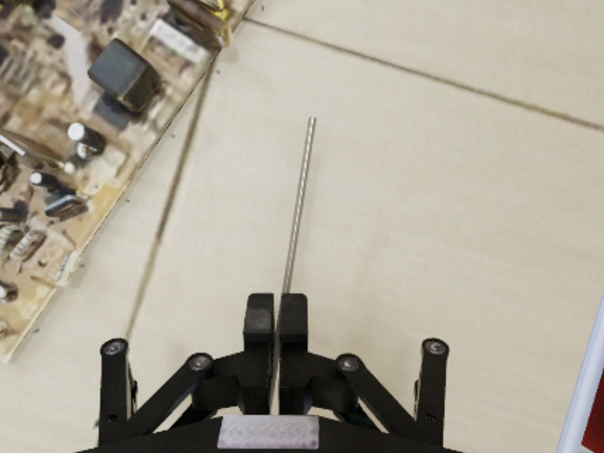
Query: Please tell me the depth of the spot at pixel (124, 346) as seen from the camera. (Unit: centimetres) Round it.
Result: 13
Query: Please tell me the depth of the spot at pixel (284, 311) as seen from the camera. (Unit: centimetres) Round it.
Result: 14
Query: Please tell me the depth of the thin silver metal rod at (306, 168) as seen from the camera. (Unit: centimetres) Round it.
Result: 15
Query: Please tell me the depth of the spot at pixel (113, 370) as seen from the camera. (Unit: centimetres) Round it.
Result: 12
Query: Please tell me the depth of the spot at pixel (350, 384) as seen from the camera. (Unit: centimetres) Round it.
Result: 12
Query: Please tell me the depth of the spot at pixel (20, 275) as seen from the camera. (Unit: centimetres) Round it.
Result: 18
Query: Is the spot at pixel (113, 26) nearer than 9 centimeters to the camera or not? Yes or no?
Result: no
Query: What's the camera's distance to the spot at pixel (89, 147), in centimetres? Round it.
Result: 18
